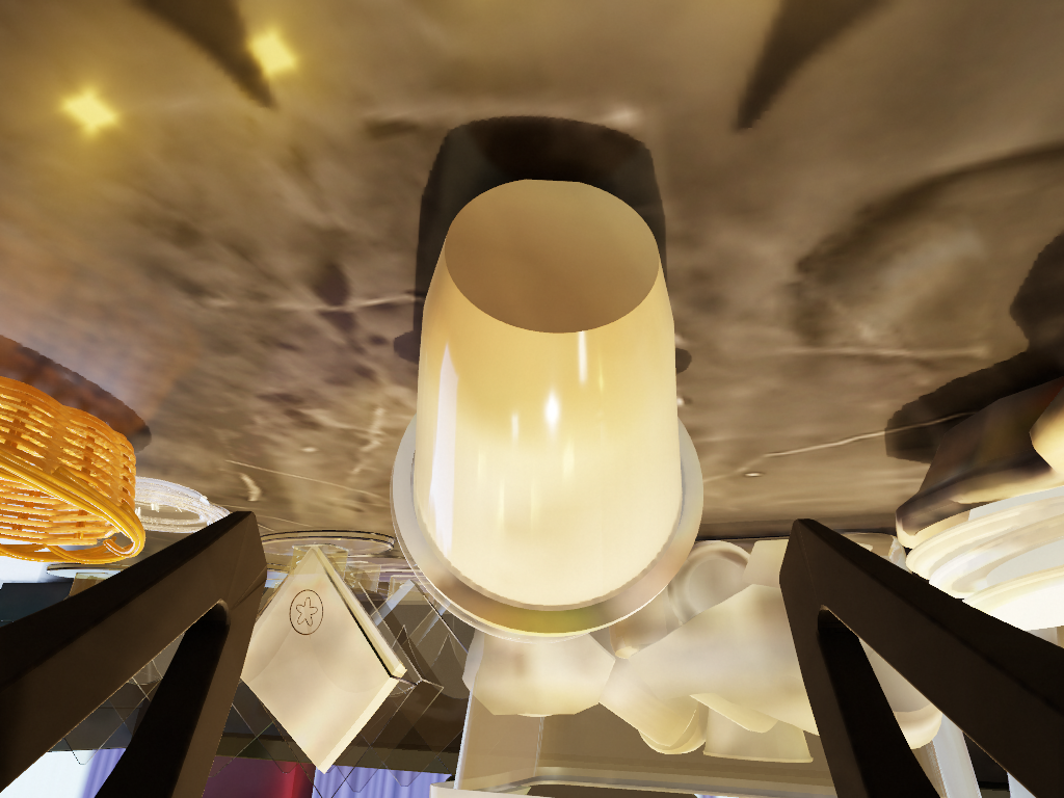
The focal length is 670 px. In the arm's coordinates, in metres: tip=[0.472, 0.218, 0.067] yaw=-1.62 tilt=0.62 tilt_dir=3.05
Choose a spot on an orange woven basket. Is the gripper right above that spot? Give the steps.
Orange woven basket: at (84, 462)
Going straight down, the gripper lands at: (533, 358)
Gap right in the picture ≈ -0.174 m
Gap up in the picture ≈ -0.139 m
Picture right, in the arm's axes = (cos(yaw), sin(yaw)) = (cos(-1.62), sin(-1.62)) = (-0.049, -0.999)
Picture up, in the arm's axes = (-sin(yaw), cos(yaw)) = (0.999, -0.049)
Move = gap right × picture right + gap up × picture up = -0.174 × (-0.049, -0.999) + (-0.139) × (0.999, -0.049) = (-0.130, 0.181) m
Target = tip + move = (0.472, 0.218) + (-0.130, 0.181) = (0.342, 0.399) m
Length of the move = √((-0.130)² + 0.181²) = 0.223 m
Lined up (within 0.02 m)? 0.223 ≥ 0.02, so no
